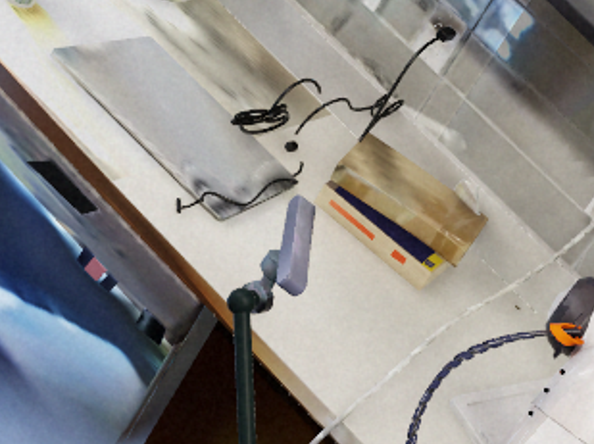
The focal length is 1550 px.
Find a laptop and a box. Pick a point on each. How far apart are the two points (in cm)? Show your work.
Laptop: at (145, 93), depth ≈ 271.3 cm
Box: at (412, 264), depth ≈ 269.1 cm
Difference across the image ≈ 55.4 cm
Depth difference = 271.3 - 269.1 = 2.2 cm
Straight-line distance = √(difference across the image² + depth difference²) = √(55.4² + 2.2²) = 55.4 cm
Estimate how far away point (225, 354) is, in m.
2.512
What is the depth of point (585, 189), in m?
2.711
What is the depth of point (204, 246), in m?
2.523
